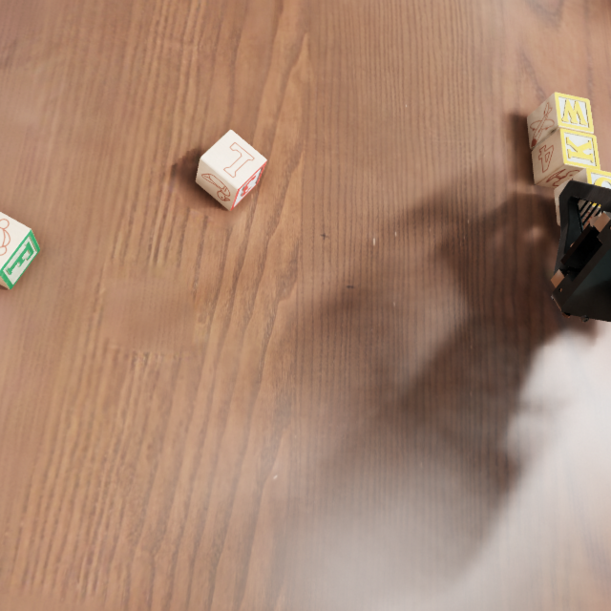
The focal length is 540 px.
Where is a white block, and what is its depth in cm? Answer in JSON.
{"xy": [231, 168], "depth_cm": 32.1}
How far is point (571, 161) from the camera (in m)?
0.375
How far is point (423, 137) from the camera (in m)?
0.394
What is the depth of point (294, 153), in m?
0.368
